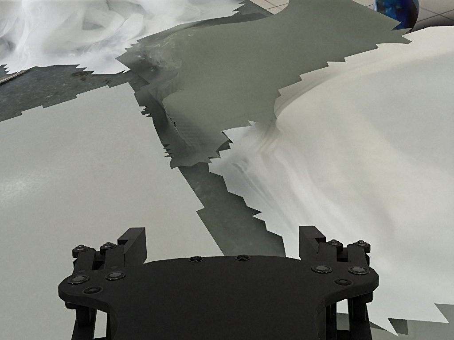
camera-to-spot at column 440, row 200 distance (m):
0.35
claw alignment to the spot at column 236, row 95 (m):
right 0.01 / up 0.09
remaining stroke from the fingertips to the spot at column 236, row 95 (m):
0.28
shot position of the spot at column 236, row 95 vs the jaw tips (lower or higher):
higher
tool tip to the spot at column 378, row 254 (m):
0.20
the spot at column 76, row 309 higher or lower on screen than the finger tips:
lower
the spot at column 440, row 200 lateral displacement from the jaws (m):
right 0.19
